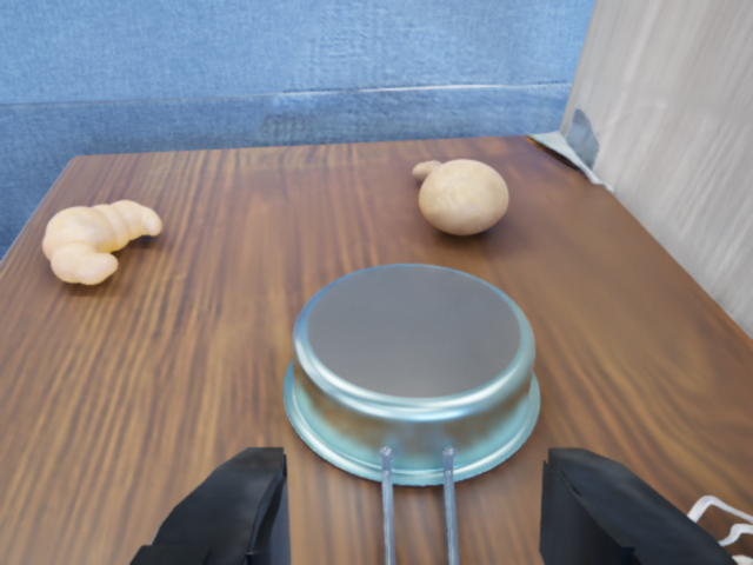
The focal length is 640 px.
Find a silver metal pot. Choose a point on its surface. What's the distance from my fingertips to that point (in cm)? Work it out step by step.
Where the fingertips would meet: at (417, 504), depth ≈ 13.0 cm
Silver metal pot: at (446, 386), depth ≈ 20.8 cm
Forward = object depth - fingertip depth = 20.8 - 13.0 = 7.8 cm
Right of the fingertips ≈ 1.4 cm
Down from the fingertips ≈ -1.1 cm
Total distance = √(forward² + right² + down²) = √(7.8² + 1.4² + (-1.1)²) = 8.0 cm
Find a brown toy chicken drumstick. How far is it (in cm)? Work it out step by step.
Position in the image: (481, 198)
Opposite edges: (418, 199), (508, 195)
Size in pixels = √((508 - 418)² + (199 - 195)²) = 90 px
Real size ≈ 4.6 cm
Depth = focal length × real size / size in pixels = 640 × 4.6 / 90 = 32.7 cm
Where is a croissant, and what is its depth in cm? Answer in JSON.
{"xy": [85, 231], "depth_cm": 31.0}
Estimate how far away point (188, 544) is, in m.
0.094
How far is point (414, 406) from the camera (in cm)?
20.2
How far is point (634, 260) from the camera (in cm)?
33.0
